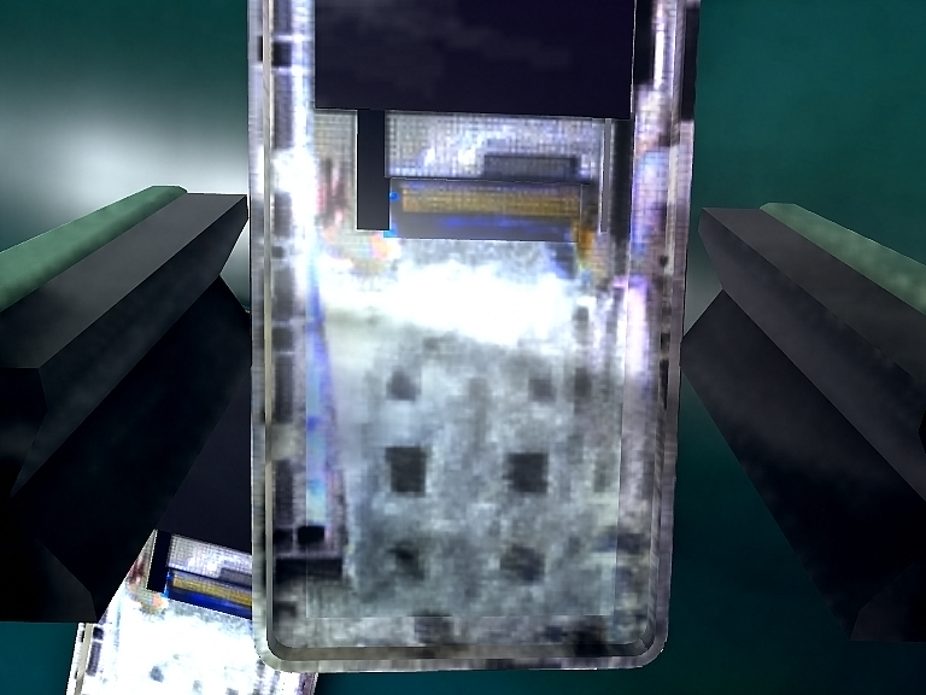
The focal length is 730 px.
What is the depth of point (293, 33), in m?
0.095
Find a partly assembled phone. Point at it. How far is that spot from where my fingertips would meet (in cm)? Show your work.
Where the fingertips would meet: at (472, 269), depth ≈ 10.0 cm
Partly assembled phone: at (484, 357), depth ≈ 10.0 cm
Ahead = object depth - fingertip depth = 10.0 - 10.0 = 0.0 cm
Right of the fingertips ≈ 0.2 cm
Down from the fingertips ≈ 1.2 cm
Straight-line distance = sqrt(ahead^2 + right^2 + down^2) = sqrt(0.0^2 + 0.2^2 + 1.2^2) = 1.2 cm
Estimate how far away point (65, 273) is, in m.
0.063
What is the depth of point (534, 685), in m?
0.180
